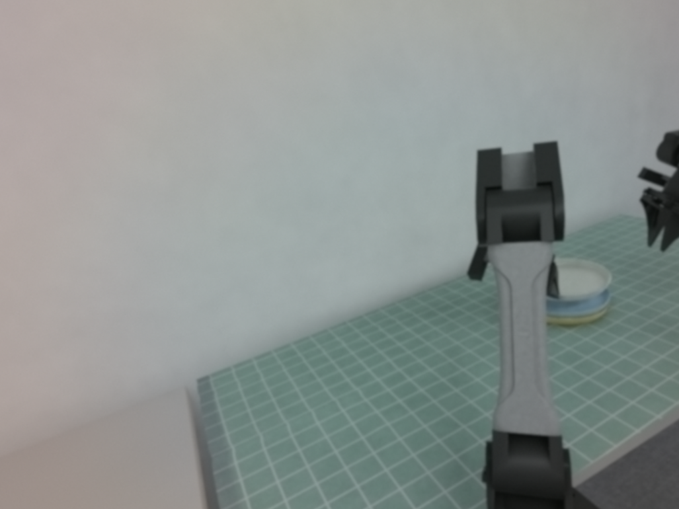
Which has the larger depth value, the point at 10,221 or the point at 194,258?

point at 194,258

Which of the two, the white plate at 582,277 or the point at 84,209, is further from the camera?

white plate at 582,277

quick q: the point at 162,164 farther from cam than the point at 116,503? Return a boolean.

True

